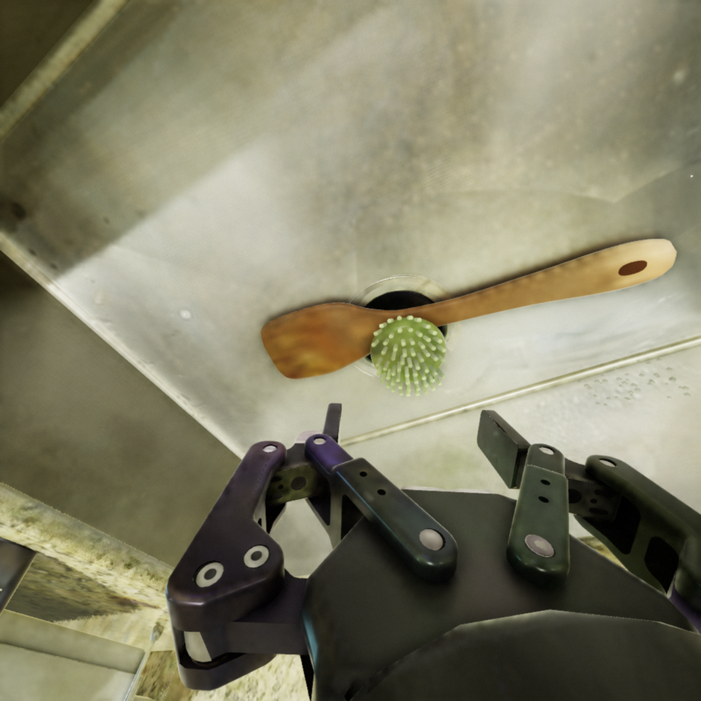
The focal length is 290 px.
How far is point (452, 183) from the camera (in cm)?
20.1
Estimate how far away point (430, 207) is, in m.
0.210
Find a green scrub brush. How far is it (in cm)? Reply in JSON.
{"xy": [409, 355], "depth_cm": 25.7}
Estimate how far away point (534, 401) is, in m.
0.283
